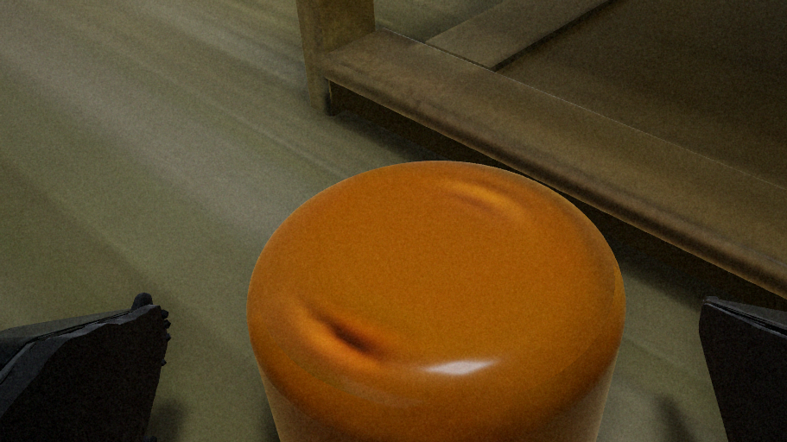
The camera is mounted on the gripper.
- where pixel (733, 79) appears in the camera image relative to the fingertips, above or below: above
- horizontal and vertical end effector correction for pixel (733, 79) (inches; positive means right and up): (3, 1)
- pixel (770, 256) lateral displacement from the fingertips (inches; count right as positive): 2
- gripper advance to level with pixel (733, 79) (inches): 3
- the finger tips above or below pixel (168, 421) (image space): above
